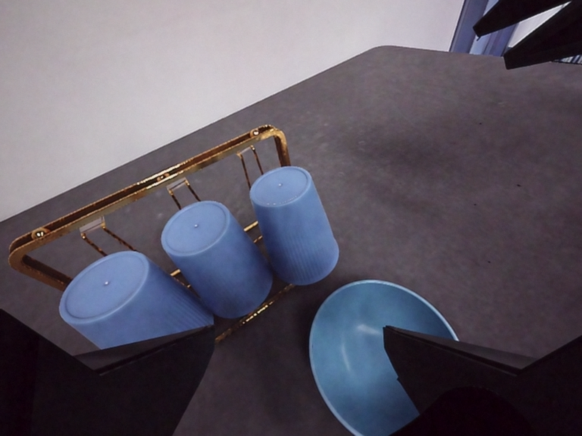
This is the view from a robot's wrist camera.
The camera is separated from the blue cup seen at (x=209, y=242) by 16.8cm.
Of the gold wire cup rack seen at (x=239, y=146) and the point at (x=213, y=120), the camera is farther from the point at (x=213, y=120).
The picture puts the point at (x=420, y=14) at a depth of 93.5cm.
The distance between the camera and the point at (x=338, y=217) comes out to 35.1cm.
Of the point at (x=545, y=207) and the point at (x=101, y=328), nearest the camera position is the point at (x=101, y=328).
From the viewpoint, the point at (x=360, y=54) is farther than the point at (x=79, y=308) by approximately 67.9cm.
